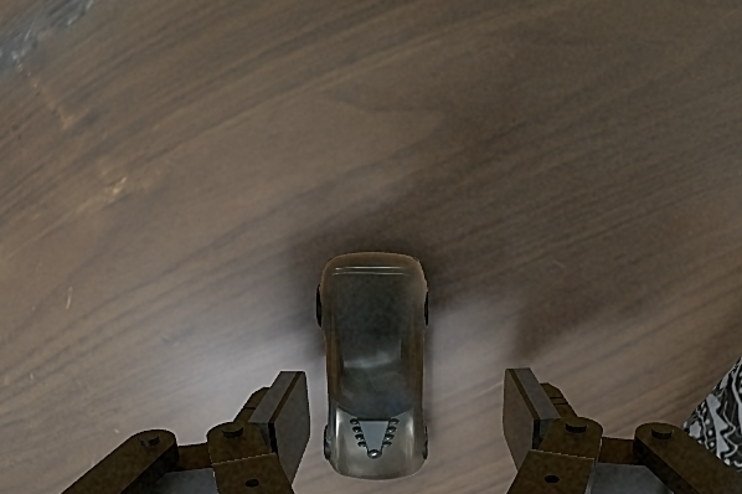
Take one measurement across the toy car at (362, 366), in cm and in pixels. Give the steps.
True size ≈ 3.1 cm
Opposite edges: (326, 366), (422, 366)
Size in the image = 422 − 326 = 96 px
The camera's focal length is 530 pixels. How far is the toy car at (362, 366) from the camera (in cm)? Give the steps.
Depth = focal length × true size ÷ size in the image = 530 × 3.1 ÷ 96 = 17.1 cm
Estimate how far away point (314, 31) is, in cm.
15.5
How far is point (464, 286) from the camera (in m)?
0.177
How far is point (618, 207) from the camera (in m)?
0.175
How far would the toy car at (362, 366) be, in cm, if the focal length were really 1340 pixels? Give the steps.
Depth = focal length × true size ÷ size in the image = 1340 × 3.1 ÷ 96 = 43.3 cm
